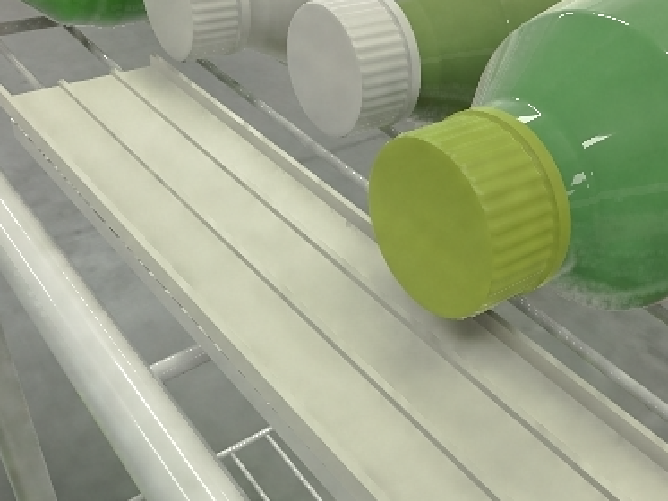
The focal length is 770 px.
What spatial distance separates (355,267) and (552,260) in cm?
4.5

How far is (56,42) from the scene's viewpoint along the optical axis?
1.169 m

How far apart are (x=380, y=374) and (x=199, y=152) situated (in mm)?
80

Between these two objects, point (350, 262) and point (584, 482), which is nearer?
point (584, 482)

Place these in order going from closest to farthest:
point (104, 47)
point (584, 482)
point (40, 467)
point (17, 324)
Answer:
point (584, 482), point (40, 467), point (17, 324), point (104, 47)

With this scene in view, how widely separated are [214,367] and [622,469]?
56.2 centimetres

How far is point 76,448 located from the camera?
23.03 inches

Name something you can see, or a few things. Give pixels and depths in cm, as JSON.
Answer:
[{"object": "white grooved strip", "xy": [217, 356], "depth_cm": 13.6}, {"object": "wire rack", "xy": [113, 382], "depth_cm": 13.2}]

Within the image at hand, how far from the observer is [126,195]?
0.168m

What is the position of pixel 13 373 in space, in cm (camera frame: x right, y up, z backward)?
(-13.8, -5.3, -34.5)

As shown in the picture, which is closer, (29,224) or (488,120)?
(488,120)

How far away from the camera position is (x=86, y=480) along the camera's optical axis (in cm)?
56.2

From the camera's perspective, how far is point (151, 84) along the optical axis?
0.210 m

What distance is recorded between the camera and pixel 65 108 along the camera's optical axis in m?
0.197

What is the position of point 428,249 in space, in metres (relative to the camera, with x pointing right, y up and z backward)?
(0.015, 0.000, -0.120)

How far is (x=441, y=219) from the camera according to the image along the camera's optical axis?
4.52 inches

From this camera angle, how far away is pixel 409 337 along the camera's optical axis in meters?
0.135
